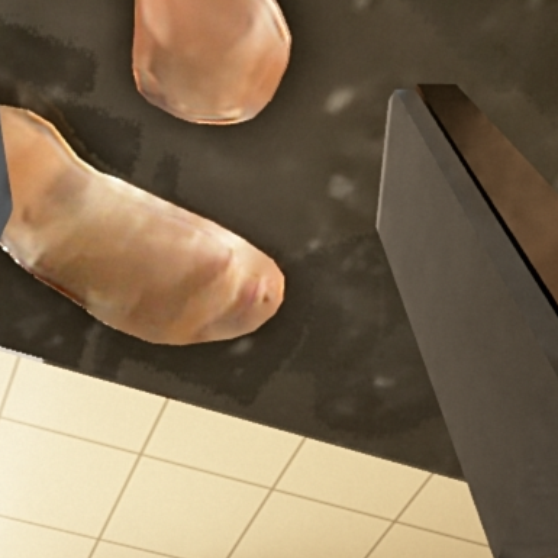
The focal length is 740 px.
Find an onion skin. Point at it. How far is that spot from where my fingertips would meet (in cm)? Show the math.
Where the fingertips would meet: pixel (194, 152), depth ≈ 7.8 cm
Onion skin: pixel (228, 64), depth ≈ 12.2 cm
Forward = object depth - fingertip depth = 12.2 - 7.8 = 4.4 cm
Right of the fingertips ≈ 0.4 cm
Down from the fingertips ≈ -1.8 cm
Total distance = sqrt(forward^2 + right^2 + down^2) = sqrt(4.4^2 + 0.4^2 + (-1.8)^2) = 4.8 cm
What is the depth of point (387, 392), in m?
0.177
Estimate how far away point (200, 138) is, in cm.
14.3
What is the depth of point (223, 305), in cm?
15.7
